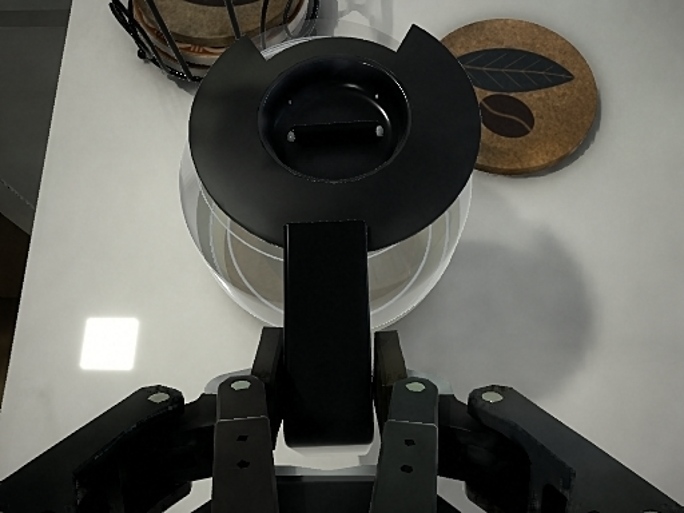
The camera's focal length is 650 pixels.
[request] depth from camera for the coffee carafe located at (306, 202)
Give it in centimetres.
[reply] Around 20.4 centimetres.
[request] Along the viewing direction, how far away is the black wire coaster holder located at (143, 54)? Give it in centimetres.
[reply] Around 37.8 centimetres.
[request] Check: the spot at (484, 74) nearer than 10 centimetres to camera?
[reply] No.
[request] What's the distance to the spot at (529, 62) from the camera position? Give it in centimetres.
[reply] Around 36.6 centimetres.
[request] Say the depth of the spot at (394, 238). Give it in centimetres.
[reply] Around 20.2 centimetres.
[request] Between the spot at (225, 473) and the spot at (2, 422), which is at greater depth?
[reply] The spot at (2, 422).
